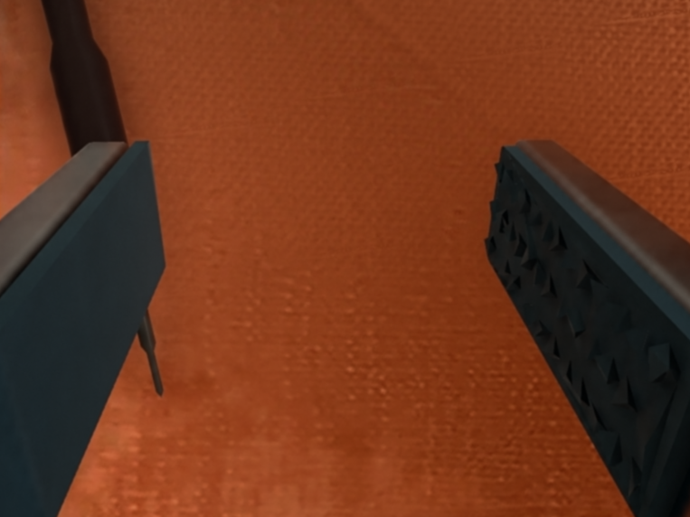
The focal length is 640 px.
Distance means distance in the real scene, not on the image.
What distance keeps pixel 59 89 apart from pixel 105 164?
82mm

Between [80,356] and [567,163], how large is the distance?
0.06m

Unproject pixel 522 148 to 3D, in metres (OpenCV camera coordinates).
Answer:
(0.025, -0.015, 0.090)

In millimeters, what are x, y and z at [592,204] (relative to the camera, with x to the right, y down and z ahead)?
(27, -6, 70)

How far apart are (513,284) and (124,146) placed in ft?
0.19

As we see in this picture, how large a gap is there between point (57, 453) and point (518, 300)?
0.06m

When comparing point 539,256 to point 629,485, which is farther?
point 539,256

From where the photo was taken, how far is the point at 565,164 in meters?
0.08

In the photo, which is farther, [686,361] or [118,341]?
[118,341]

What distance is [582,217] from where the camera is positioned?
6.8cm

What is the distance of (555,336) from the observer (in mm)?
72

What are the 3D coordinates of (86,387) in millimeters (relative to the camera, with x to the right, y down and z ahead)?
(-26, 13, 63)

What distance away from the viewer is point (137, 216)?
0.272 ft

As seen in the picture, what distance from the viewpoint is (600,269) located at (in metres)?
0.06

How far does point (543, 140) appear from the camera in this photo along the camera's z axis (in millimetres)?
93

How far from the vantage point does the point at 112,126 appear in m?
0.15

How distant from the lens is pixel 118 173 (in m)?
0.08

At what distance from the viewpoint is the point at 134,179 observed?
0.267 ft

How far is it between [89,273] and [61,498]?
0.85 inches

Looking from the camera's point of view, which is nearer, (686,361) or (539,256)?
(686,361)
